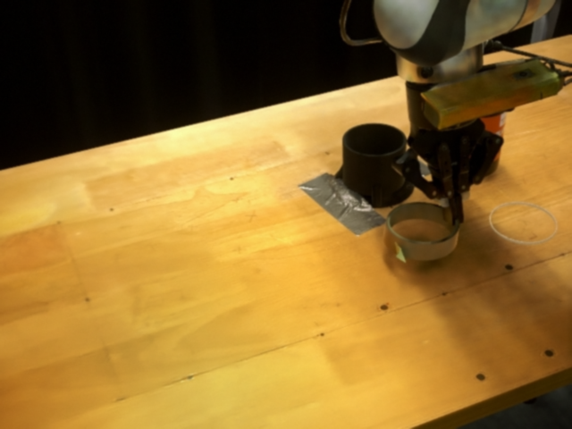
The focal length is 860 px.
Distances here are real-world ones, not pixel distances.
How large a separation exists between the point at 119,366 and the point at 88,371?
0.099 feet

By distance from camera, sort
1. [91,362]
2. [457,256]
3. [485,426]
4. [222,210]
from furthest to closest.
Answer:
[485,426] → [222,210] → [457,256] → [91,362]

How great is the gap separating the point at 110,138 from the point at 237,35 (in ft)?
0.942

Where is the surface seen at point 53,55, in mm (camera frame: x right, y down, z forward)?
(-369, -251, 1355)

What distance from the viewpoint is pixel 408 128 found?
120.5 cm

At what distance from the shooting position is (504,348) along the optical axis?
0.871 meters

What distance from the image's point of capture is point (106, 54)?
4.542ft

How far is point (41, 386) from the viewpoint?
0.843 meters

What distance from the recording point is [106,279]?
0.966 meters

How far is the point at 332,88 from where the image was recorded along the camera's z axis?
1.625 m

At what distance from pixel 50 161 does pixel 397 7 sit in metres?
0.611

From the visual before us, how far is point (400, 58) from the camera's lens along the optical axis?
87.6cm

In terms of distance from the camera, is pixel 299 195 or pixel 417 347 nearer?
pixel 417 347

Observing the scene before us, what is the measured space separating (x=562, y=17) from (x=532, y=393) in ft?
3.122

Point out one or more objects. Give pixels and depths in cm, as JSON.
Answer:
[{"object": "circular ring", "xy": [415, 248], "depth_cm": 93.4}, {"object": "dark cylindrical holder", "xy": [359, 178], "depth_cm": 105.4}]

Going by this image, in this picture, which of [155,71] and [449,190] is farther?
[155,71]

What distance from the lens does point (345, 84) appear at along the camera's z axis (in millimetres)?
1628

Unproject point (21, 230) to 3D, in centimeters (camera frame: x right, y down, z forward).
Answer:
(-32.2, 1.9, 104.0)
